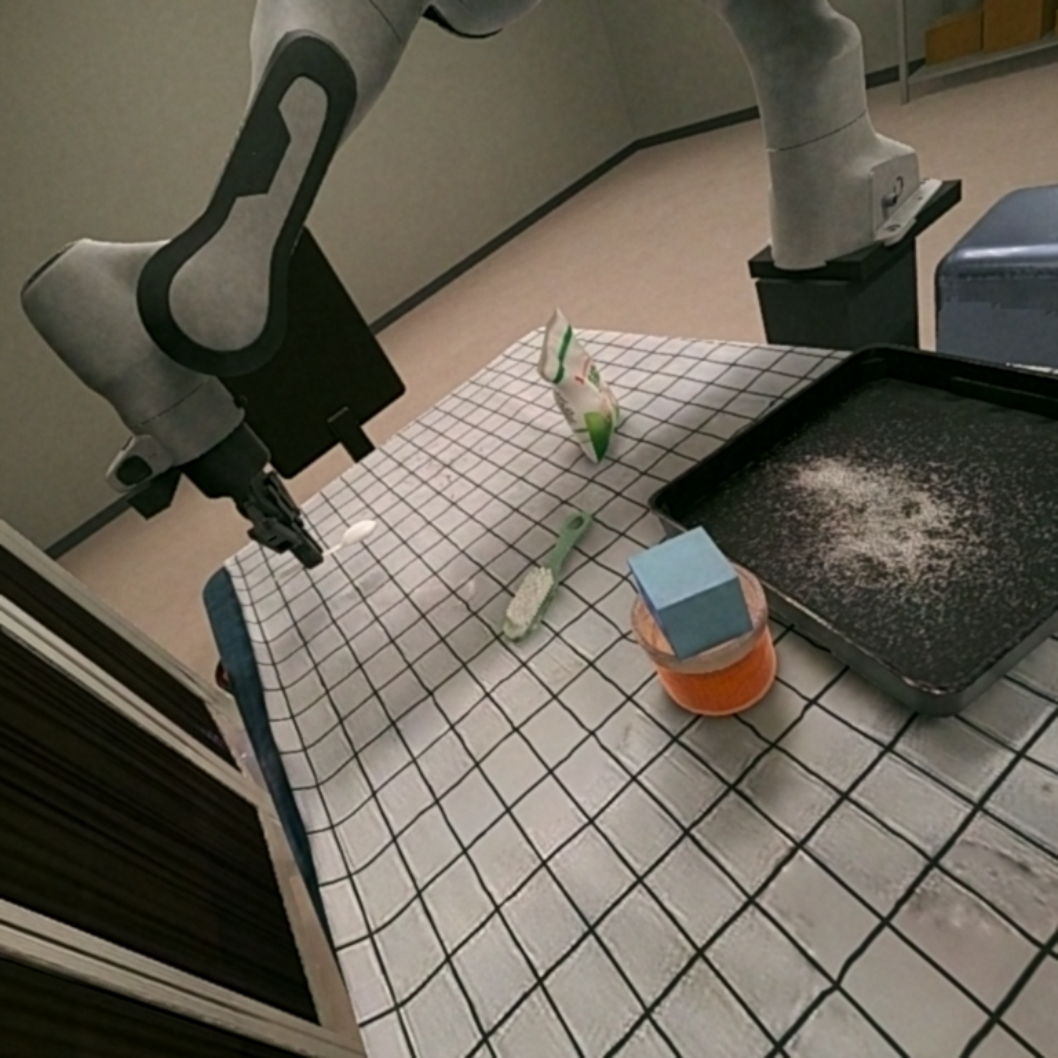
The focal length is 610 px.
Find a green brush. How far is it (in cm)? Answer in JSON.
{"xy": [537, 594], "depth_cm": 54.1}
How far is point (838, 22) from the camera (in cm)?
64.7
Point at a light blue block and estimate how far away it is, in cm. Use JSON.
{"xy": [685, 584], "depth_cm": 34.3}
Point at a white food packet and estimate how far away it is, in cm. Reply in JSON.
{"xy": [569, 380], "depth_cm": 62.2}
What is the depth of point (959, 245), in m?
0.667
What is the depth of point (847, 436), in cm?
54.2
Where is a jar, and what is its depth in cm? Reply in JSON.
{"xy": [759, 671], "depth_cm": 38.5}
